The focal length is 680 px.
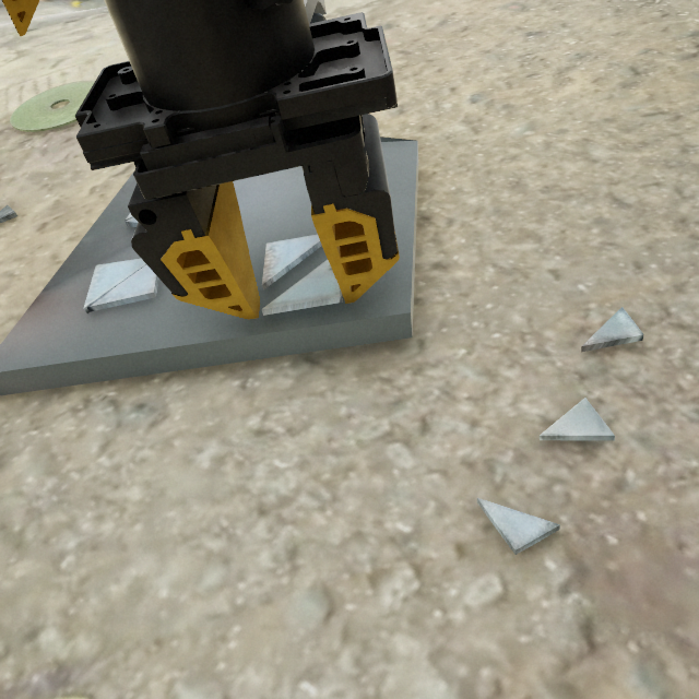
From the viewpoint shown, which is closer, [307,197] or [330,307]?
[330,307]

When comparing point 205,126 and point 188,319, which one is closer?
point 205,126

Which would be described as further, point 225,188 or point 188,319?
point 188,319

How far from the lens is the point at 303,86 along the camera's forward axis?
200 mm

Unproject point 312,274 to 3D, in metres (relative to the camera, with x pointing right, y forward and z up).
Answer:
(-0.016, 0.293, 0.032)

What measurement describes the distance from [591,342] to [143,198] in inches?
6.73

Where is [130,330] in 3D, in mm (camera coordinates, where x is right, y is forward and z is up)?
(-96, 299, 8)

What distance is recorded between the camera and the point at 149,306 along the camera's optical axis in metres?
0.31

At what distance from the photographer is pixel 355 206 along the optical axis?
0.22 meters

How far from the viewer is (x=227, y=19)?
18.4 cm

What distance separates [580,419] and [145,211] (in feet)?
0.54

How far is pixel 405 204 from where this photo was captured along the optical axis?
32.6 centimetres

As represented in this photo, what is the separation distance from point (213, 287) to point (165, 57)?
0.10 m

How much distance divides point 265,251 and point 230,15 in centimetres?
13.9

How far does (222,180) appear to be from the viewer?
0.21m

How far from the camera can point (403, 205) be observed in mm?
326

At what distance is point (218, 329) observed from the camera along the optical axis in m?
0.29

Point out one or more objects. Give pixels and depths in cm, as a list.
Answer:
- steel triangle offcut (134,292): 31.4 cm
- green cutting disc (31,121): 52.5 cm
